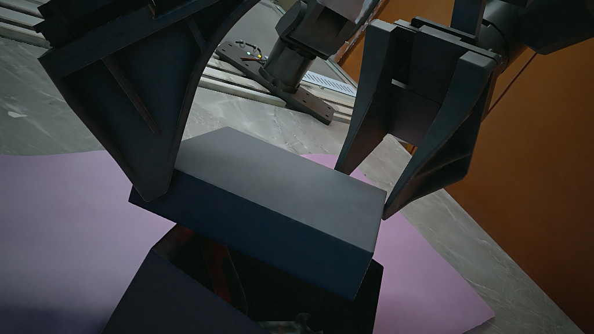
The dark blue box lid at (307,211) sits 273 millimeters from the camera.
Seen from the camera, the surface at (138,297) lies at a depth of 264 millimeters.
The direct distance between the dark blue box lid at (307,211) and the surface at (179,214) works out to 66 millimeters.
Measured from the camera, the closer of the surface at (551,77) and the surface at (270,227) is the surface at (270,227).
